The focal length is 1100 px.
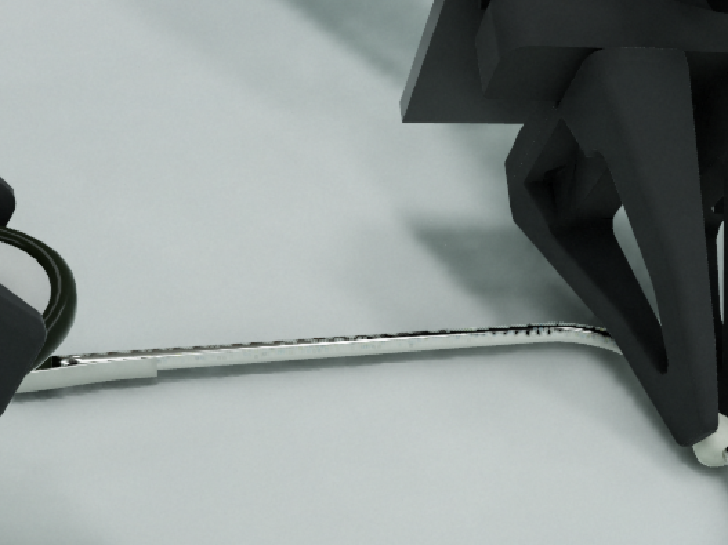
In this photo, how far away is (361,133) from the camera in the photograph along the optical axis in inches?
13.92

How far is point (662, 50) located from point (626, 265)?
0.055m

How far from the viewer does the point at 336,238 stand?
0.970 feet

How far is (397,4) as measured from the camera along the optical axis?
46.7 centimetres

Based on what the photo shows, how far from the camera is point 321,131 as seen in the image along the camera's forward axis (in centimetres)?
35.2

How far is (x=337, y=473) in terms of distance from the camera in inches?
8.56

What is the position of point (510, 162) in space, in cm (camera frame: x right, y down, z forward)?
(3.7, -2.8, 27.2)

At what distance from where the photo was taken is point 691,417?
0.218 m

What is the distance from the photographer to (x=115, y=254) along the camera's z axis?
0.281 metres

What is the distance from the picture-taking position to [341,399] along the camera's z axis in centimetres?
23.7

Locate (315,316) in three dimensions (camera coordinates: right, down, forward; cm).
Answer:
(-1.1, 1.0, 26.3)

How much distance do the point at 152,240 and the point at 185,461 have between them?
84 millimetres

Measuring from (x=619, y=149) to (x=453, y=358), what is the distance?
65mm

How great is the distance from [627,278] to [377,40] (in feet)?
0.684

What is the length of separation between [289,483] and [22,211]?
4.79 inches

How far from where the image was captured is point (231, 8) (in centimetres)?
44.2

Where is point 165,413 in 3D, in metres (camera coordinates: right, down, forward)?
(-0.039, 0.028, 0.230)
